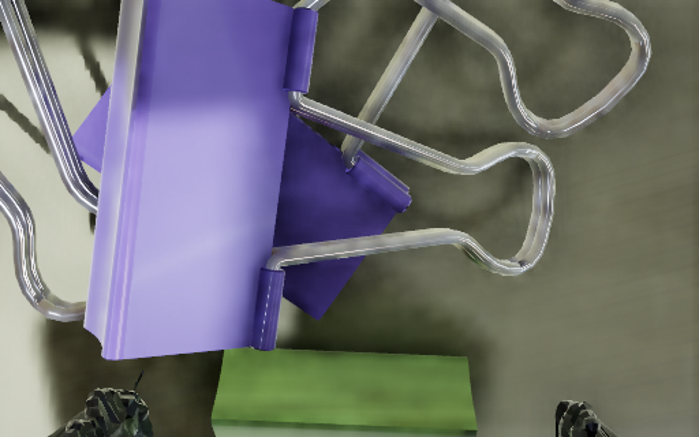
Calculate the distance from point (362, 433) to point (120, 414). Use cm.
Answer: 2.9 centimeters
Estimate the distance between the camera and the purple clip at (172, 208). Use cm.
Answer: 6.7 centimeters
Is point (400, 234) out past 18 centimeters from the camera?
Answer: No
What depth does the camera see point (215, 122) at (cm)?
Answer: 6.9 centimeters
